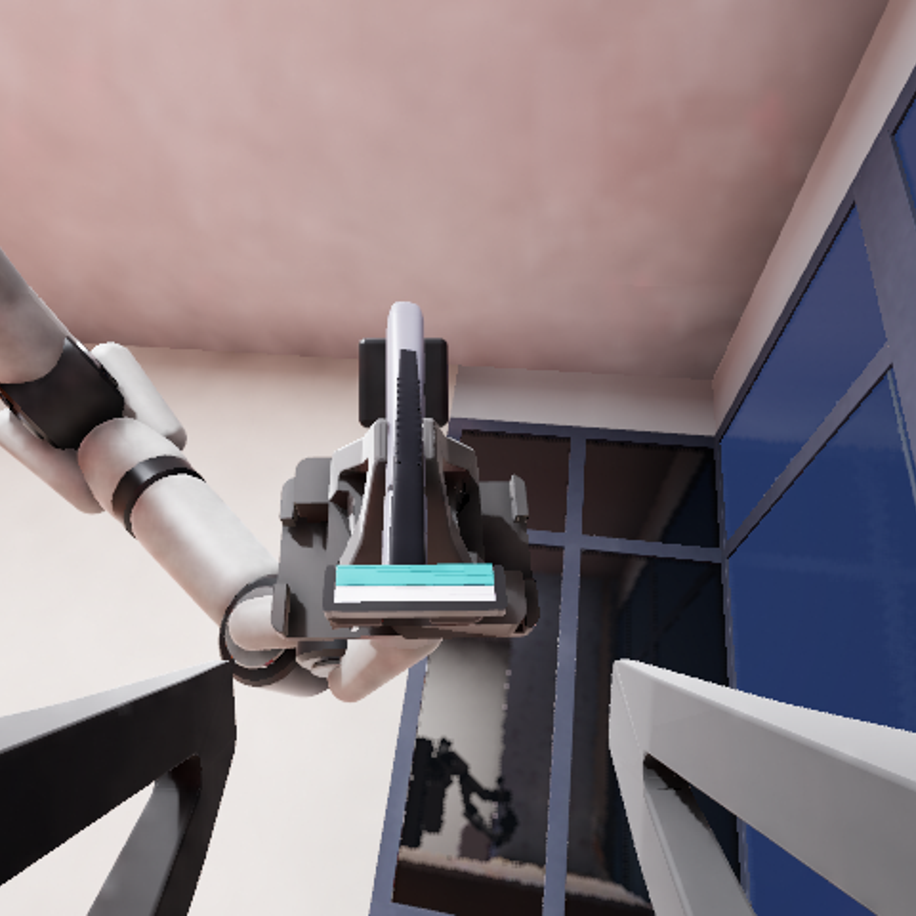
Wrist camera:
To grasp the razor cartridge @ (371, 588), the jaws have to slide left.
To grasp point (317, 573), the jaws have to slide left.
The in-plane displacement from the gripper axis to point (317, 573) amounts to 0.04m to the left and 0.04m down.
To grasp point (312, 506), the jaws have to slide left.
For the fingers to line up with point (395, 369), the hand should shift 0.01m to the left.
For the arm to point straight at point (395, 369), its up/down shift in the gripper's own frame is 0.04m up.
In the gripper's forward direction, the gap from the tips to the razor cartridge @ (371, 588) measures 0.05m.
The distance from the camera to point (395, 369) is 0.20m.
